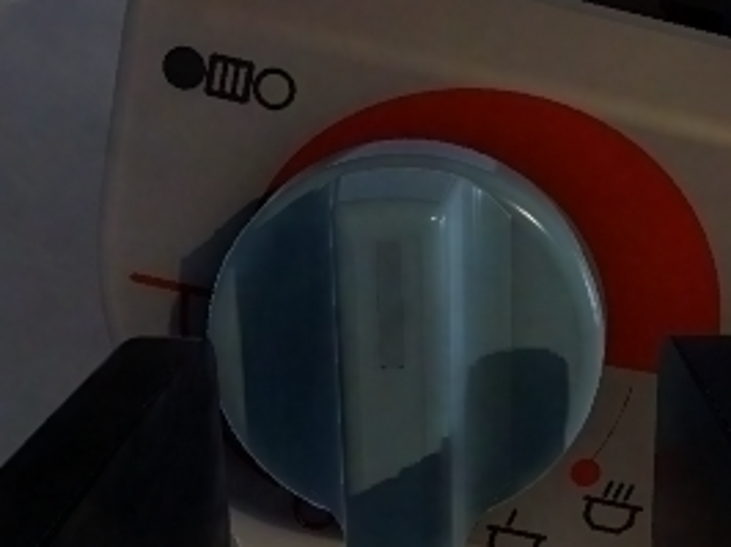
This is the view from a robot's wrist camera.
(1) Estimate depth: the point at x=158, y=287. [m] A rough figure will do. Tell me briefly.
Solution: The point at x=158, y=287 appears at a camera distance of 0.10 m.
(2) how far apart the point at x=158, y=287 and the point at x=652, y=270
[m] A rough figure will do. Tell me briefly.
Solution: Between the point at x=158, y=287 and the point at x=652, y=270, the distance is 0.05 m.
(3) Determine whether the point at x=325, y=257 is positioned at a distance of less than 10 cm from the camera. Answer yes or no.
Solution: yes
